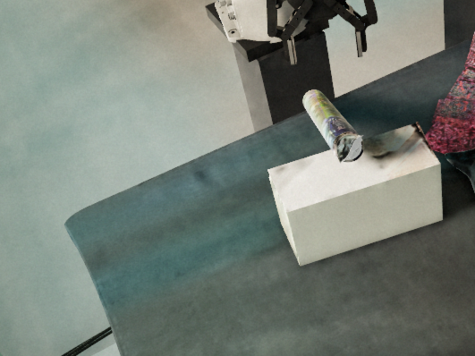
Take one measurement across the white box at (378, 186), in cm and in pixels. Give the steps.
Real size ~ 21.4 cm
Endpoints: (280, 219), (440, 167)
Apparent size = sqrt((440 - 280)**2 + (219 - 167)**2) = 168 px
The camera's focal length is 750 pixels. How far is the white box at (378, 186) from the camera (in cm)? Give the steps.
Depth = focal length * real size / apparent size = 750 * 21.4 / 168 = 95.5 cm
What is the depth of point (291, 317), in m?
0.93
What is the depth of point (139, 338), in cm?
95.4
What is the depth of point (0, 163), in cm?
249.4
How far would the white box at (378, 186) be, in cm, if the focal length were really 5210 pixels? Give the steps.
Depth = focal length * real size / apparent size = 5210 * 21.4 / 168 = 663.7 cm
